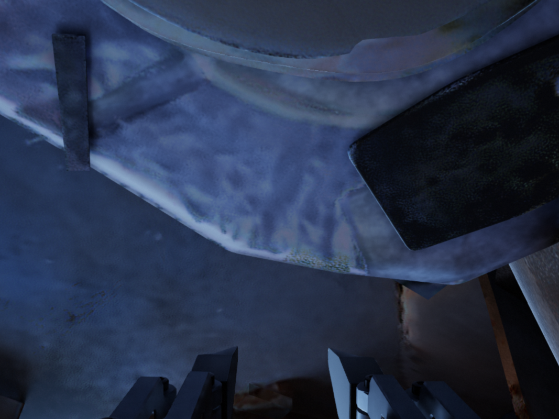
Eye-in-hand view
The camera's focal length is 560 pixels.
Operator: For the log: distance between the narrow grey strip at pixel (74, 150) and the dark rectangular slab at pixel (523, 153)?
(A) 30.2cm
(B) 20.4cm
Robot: A
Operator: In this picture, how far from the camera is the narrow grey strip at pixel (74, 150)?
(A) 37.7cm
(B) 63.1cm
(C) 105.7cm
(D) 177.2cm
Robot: A
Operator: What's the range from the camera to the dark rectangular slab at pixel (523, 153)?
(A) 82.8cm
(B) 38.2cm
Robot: B
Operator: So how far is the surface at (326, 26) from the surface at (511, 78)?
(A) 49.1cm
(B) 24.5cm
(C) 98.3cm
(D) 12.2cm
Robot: D
